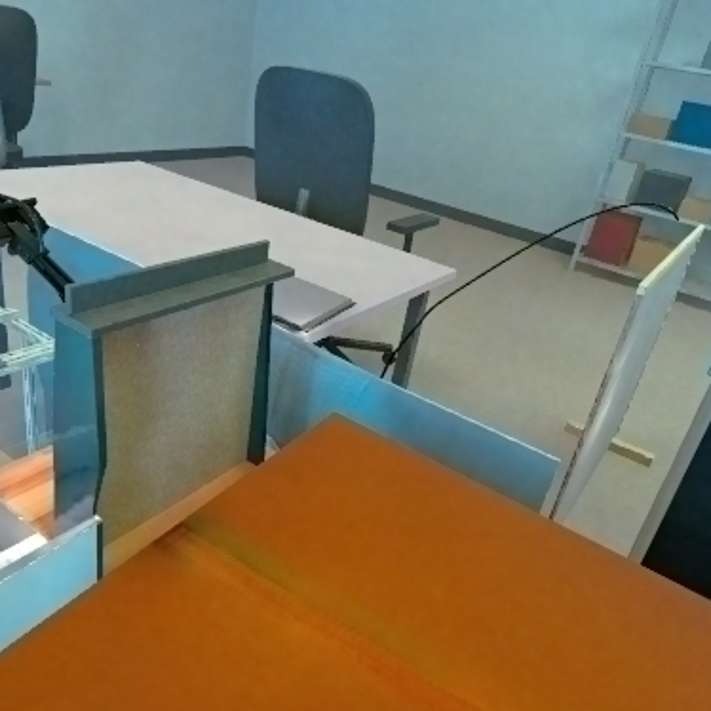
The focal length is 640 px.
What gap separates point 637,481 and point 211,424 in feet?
5.90

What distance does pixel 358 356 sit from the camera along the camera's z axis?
279.5 cm

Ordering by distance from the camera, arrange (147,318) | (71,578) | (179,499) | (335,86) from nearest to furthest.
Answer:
(147,318)
(71,578)
(179,499)
(335,86)

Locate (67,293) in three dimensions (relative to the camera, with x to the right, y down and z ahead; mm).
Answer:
(-310, -67, 680)

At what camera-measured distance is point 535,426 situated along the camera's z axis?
250.8 centimetres

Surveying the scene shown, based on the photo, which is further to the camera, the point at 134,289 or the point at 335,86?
the point at 335,86

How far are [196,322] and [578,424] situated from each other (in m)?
1.97

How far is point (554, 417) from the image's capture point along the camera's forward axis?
102.49 inches

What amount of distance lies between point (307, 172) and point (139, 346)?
4.706 feet

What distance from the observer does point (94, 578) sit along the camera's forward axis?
2.694ft

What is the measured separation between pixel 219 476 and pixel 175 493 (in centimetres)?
10.0

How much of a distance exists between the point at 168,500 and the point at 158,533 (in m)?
0.06

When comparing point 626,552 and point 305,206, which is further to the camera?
point 305,206

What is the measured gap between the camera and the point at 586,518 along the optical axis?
2.04 metres

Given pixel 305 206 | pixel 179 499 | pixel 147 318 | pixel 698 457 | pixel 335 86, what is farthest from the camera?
pixel 305 206

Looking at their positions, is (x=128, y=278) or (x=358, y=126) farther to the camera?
(x=358, y=126)

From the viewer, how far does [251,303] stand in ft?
3.15

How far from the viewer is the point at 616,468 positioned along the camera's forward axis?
2.34 m

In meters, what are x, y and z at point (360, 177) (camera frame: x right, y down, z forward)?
(0.012, -0.550, 1.993)

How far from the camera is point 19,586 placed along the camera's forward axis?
71.4 cm

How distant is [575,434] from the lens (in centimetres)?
249.4

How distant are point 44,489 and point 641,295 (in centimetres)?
122.8

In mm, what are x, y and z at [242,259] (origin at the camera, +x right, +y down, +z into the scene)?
(-160, -135, 899)
